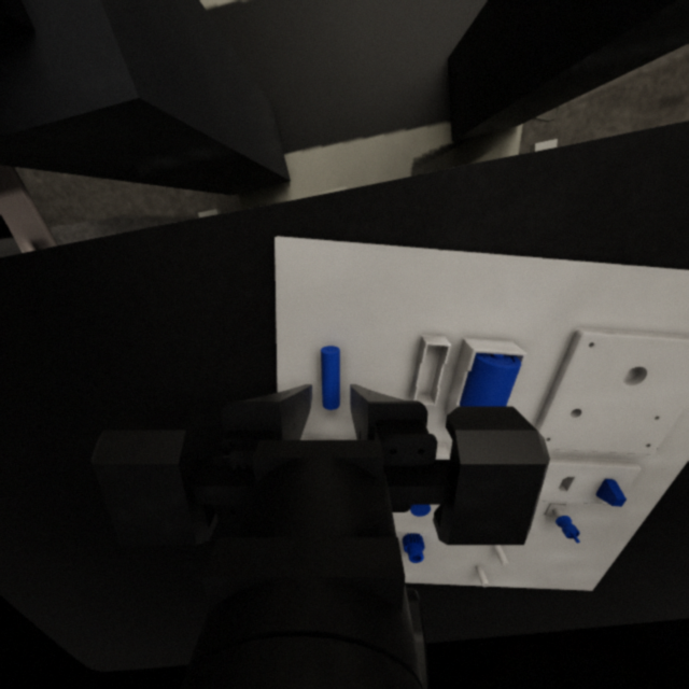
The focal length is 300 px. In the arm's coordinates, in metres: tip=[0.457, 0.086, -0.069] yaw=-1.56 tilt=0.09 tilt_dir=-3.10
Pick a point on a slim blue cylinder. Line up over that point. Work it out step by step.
Slim blue cylinder: at (326, 353)
Where the gripper would land: (331, 382)
Error right in the picture ≈ -0.004 m
Error up in the picture ≈ 0.024 m
Picture right, in the arm's axes = (cos(yaw), sin(yaw)) = (cos(-1.56), sin(-1.56)) = (0.011, -1.000)
Picture up, in the arm's axes = (-sin(yaw), cos(yaw)) = (1.000, 0.011)
Move = error right × picture right + error up × picture up = -0.004 × (0.011, -1.000) + 0.024 × (1.000, 0.011) = (0.024, 0.004) m
Target = tip + move = (0.457, 0.086) + (0.024, 0.004) = (0.481, 0.090) m
Length of the move = √(0.024² + 0.004²) = 0.024 m
Lined up before moving (within 0.02 m)? 0.024 ≥ 0.02, so no
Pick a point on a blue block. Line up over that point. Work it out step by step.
Blue block: at (610, 486)
Where the gripper would land: (331, 382)
Error right in the picture ≈ 0.253 m
Error up in the picture ≈ -0.112 m
Picture right, in the arm's axes = (cos(yaw), sin(yaw)) = (cos(-1.56), sin(-1.56)) = (0.011, -1.000)
Picture up, in the arm's axes = (-sin(yaw), cos(yaw)) = (1.000, 0.011)
Move = error right × picture right + error up × picture up = 0.253 × (0.011, -1.000) + (-0.112) × (1.000, 0.011) = (-0.109, -0.254) m
Target = tip + move = (0.457, 0.086) + (-0.109, -0.254) = (0.348, -0.168) m
Length of the move = √((-0.109)² + (-0.254)²) = 0.276 m
Lined up before moving (within 0.02 m)? 0.276 ≥ 0.02, so no
